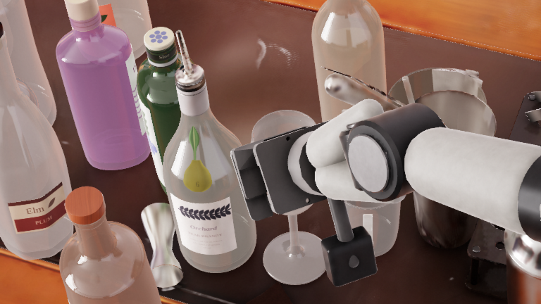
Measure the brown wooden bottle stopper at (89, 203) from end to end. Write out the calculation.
True size: about 3.5 cm
Edges: (66, 211), (104, 199)
Size in pixels = sqrt((104 - 66)^2 + (211 - 199)^2) = 40 px
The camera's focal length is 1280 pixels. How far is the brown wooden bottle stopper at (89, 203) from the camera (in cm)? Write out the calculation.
Depth = focal length * true size / size in pixels = 1280 * 3.5 / 40 = 112.0 cm
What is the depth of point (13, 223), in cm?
133.4
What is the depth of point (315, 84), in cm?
154.1
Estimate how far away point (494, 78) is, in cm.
151.8
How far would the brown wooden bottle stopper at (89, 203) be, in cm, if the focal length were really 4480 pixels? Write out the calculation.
Depth = focal length * true size / size in pixels = 4480 * 3.5 / 40 = 392.0 cm
